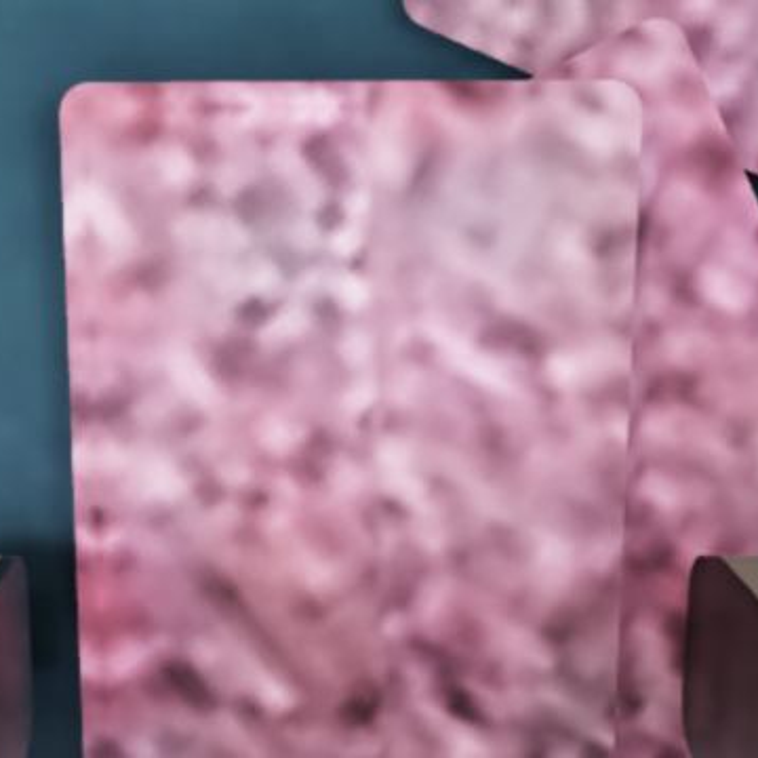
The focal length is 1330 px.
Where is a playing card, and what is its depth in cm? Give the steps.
Position in the image: (300, 369)
Opposite edges: (72, 419), (629, 419)
Apparent size = 629 - 72 = 557 px
Actual size ~ 5.7 cm
Depth = focal length * actual size / apparent size = 1330 * 5.7 / 557 = 13.6 cm
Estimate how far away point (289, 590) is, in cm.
13.9
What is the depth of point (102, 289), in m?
0.134
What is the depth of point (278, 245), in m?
0.133
